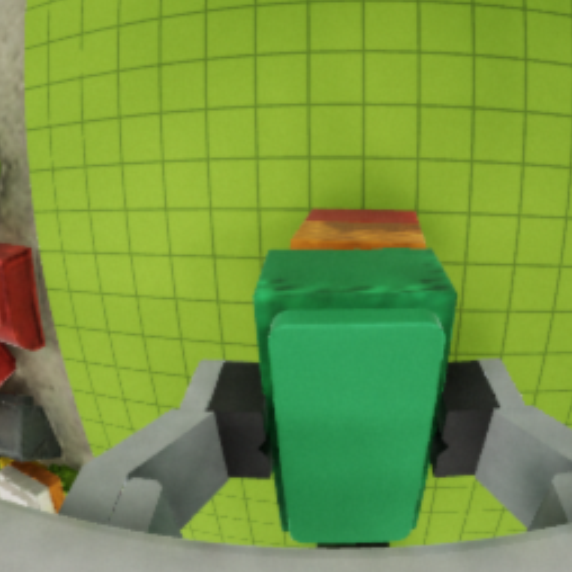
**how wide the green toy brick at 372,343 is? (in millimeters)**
30 mm.

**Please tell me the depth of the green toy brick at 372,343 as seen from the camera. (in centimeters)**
6.6 cm.

